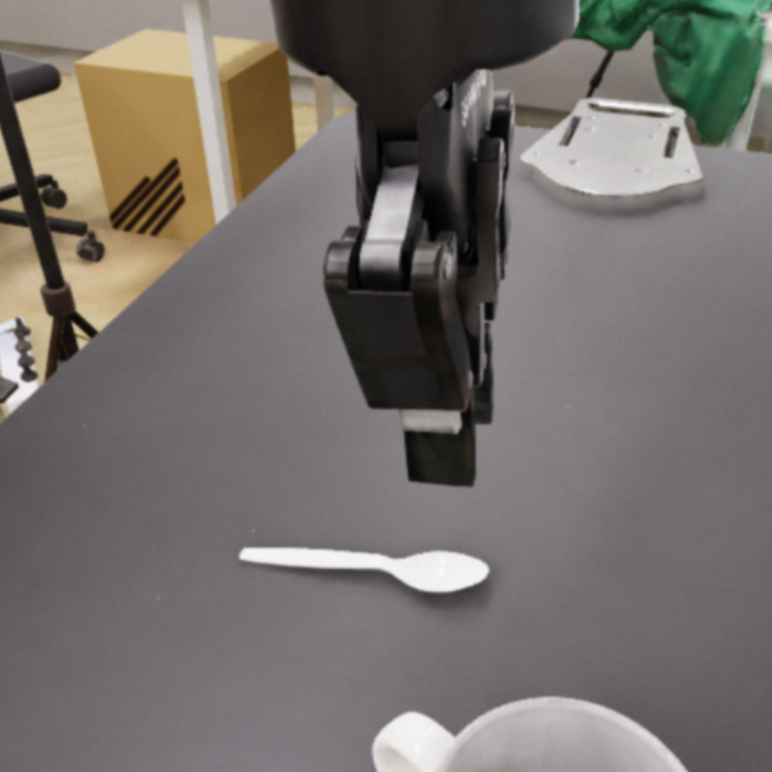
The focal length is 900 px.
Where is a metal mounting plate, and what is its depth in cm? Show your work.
Pixel: (604, 163)
Edges: (520, 155), (696, 155)
Size in pixels = 696 − 520 = 176 px
Real size ≈ 18.9 cm
Distance = focal length × real size / size in pixels = 900 × 18.9 / 176 = 96.6 cm
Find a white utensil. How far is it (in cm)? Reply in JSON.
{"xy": [471, 572], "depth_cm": 50.7}
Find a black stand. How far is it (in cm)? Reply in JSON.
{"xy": [38, 223], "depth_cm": 116.7}
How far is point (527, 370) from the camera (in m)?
0.68
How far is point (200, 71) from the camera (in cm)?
194.2
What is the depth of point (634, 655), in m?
0.47
